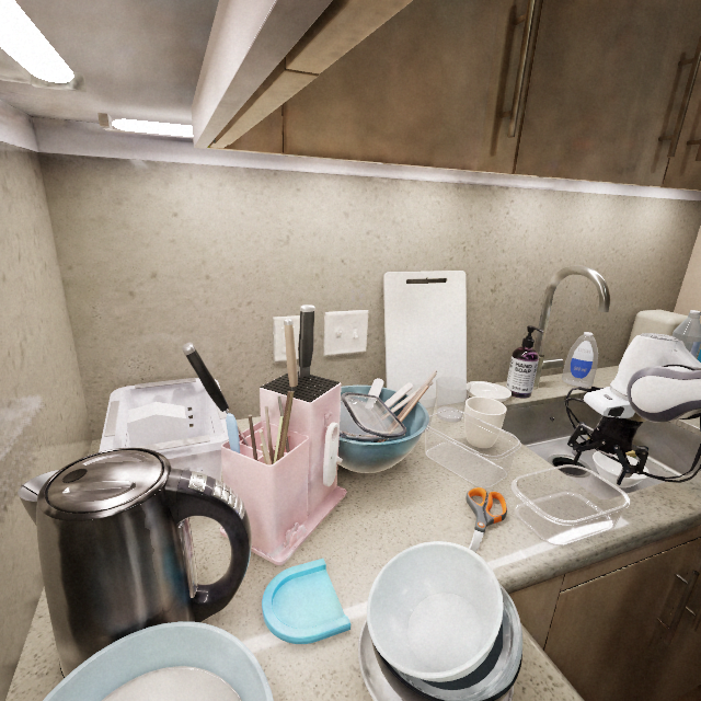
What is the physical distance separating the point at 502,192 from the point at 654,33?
1.367ft

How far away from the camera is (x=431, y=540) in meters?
0.705

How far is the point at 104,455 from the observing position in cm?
48.4

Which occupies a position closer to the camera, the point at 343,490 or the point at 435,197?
the point at 343,490

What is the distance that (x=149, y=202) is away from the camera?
0.834 metres

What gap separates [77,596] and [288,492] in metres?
0.293

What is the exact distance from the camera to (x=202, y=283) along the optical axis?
36.23 inches

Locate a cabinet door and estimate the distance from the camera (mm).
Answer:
(609, 633), 884 mm

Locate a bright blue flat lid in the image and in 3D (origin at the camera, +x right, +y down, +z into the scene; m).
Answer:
[308,619], at (-0.056, 0.357, 0.559)

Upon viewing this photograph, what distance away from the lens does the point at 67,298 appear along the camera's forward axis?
0.835 metres

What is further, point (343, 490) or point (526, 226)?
point (526, 226)

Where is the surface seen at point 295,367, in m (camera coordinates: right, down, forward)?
(-0.089, 0.027, 0.679)

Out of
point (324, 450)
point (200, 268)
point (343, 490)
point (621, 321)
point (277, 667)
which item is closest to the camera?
point (277, 667)

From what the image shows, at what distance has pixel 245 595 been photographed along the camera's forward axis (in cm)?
59.2

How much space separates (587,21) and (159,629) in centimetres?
108.4

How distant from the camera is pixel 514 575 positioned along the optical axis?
0.646 m

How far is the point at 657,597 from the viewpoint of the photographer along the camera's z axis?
0.915 metres

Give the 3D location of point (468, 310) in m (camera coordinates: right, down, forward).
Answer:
(0.340, -0.116, 1.218)

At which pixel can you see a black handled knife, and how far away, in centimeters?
(303,344), 71.9 centimeters

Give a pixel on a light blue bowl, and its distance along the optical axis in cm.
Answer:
(250, 676), 41.5 cm

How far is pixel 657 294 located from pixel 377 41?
55.87 inches

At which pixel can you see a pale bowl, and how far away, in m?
[411,622], 0.506 m
